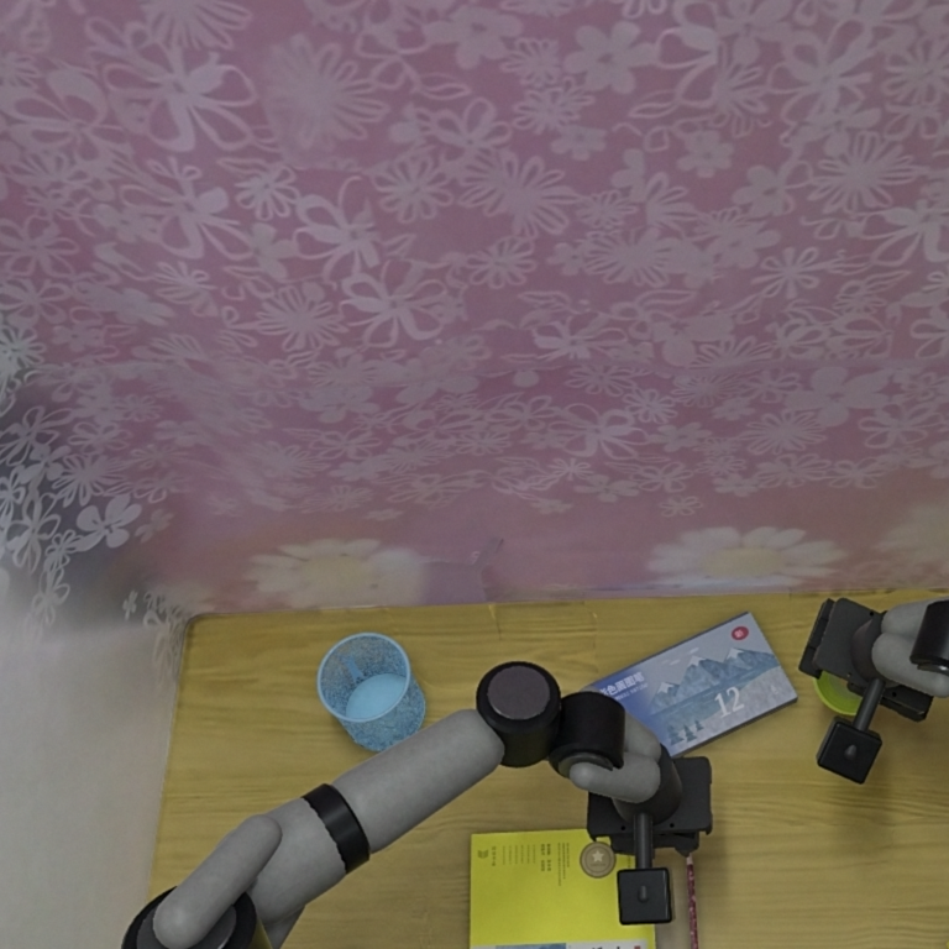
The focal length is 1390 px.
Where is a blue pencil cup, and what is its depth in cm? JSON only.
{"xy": [389, 698], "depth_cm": 141.6}
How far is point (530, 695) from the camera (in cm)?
103.6
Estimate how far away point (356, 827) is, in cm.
96.7
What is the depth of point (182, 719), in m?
1.43
